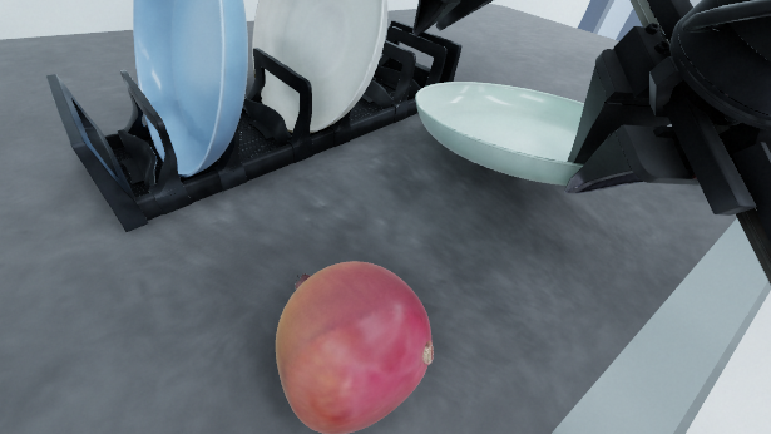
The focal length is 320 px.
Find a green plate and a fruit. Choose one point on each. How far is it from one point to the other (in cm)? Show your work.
Green plate: at (472, 117), depth ≈ 32.7 cm
Fruit: at (335, 317), depth ≈ 12.9 cm
Difference across the image ≈ 17.9 cm
Depth difference = 32.7 - 12.9 = 19.8 cm
Total distance = √(difference across the image² + depth difference²) = √(17.9² + 19.8²) = 26.7 cm
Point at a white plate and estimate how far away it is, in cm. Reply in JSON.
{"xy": [330, 24], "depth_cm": 32.4}
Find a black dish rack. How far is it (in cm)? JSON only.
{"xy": [248, 154], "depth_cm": 31.6}
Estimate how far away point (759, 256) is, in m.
0.116
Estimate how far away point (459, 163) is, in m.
0.346
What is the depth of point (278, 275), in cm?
22.7
